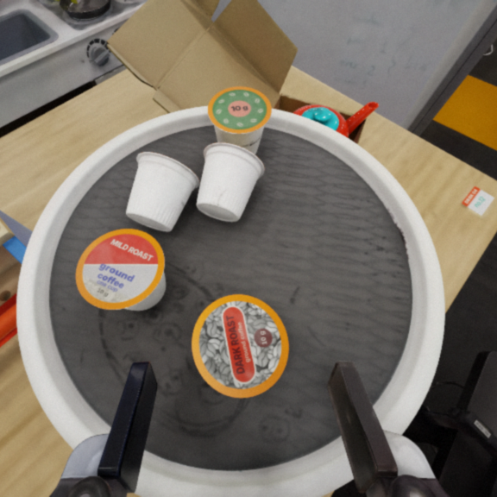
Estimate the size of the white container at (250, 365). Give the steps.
Physical span ≈ 5.0 cm
Edges: (204, 310), (276, 382)
Span in pixels = sqrt((276 - 204)^2 + (382 - 310)^2) = 102 px
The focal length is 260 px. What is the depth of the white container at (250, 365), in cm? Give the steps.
Depth = focal length * physical span / span in pixels = 260 * 5.0 / 102 = 12.7 cm
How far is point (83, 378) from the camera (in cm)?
16.5
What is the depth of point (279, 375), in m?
0.128
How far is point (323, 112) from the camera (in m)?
0.372
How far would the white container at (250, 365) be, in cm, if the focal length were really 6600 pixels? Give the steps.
Depth = focal length * physical span / span in pixels = 6600 * 5.0 / 102 = 323.5 cm
